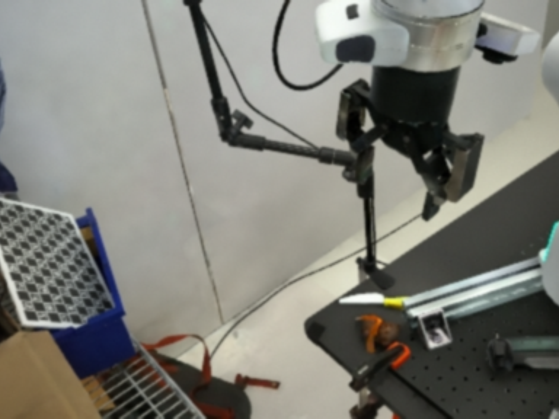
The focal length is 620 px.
Query: Depth estimate for the dark elongated block near (511, 346), please. Answer in m. Leave out the unit.
Result: 0.881
Query: Depth estimate for the spot at pixel (207, 383), please. Answer in m. Leave out the unit.
Result: 1.677
Query: Depth estimate for the toy knife near (353, 300), please. Answer in m. Leave out the unit.
Result: 1.039
